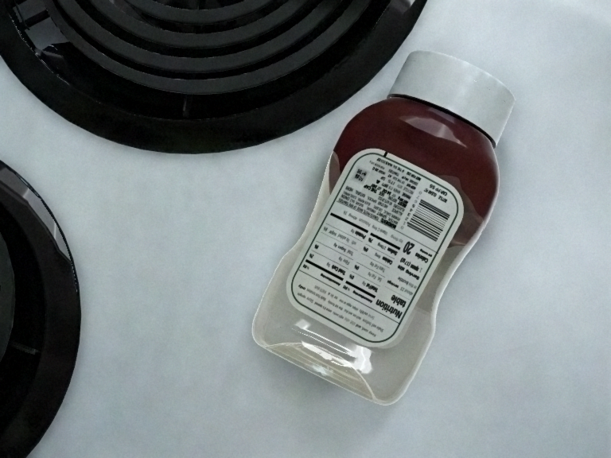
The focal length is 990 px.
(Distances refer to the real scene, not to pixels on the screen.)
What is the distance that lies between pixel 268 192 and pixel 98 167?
86 mm

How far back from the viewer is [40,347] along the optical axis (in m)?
0.481

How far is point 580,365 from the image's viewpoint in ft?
1.461

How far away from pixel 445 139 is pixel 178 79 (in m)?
0.141

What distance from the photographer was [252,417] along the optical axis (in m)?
0.458

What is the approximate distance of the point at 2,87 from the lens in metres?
0.497

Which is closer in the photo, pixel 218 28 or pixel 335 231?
pixel 335 231

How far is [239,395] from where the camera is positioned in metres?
0.461

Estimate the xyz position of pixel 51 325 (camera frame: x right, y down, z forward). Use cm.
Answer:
(-12.1, 4.6, 47.1)

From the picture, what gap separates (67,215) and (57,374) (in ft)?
0.253

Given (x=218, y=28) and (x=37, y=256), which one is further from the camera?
(x=218, y=28)

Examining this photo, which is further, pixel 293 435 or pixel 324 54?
pixel 324 54

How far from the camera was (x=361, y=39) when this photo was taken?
18.62 inches

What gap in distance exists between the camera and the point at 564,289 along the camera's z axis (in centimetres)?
45.2

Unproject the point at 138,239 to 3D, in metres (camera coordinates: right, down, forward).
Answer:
(-0.081, 0.005, 0.477)

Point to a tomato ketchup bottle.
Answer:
[418, 205]

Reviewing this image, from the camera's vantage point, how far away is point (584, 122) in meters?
0.462

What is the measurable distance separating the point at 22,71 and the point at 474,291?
0.247 m
